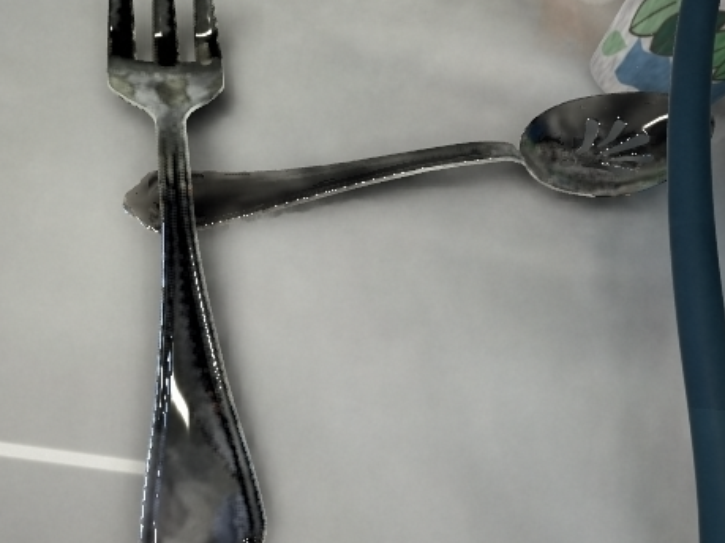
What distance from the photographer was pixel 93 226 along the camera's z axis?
0.130 meters

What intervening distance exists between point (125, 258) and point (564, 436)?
13.3 centimetres

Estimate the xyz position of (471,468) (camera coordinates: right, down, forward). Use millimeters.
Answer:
(27, 50, 125)

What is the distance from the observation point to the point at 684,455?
0.471 feet

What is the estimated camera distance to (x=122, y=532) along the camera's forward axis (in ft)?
0.322

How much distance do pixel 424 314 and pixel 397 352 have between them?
1.6 cm

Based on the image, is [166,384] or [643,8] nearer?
[166,384]

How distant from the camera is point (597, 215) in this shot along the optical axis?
0.619 ft

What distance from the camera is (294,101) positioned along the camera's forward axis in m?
0.179

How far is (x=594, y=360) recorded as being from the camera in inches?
6.00

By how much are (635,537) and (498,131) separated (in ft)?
0.483

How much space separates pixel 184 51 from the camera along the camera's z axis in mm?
178

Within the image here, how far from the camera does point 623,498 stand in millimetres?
132

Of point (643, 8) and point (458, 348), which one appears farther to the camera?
point (643, 8)

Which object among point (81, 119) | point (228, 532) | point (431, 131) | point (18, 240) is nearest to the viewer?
point (228, 532)

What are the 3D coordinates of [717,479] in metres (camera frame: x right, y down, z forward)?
(0.065, 0.038, 0.093)

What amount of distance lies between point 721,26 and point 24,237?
0.856ft

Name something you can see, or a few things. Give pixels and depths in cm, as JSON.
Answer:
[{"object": "silver fork", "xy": [184, 513], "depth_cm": 9.9}, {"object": "power cord", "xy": [721, 411], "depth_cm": 9.4}]
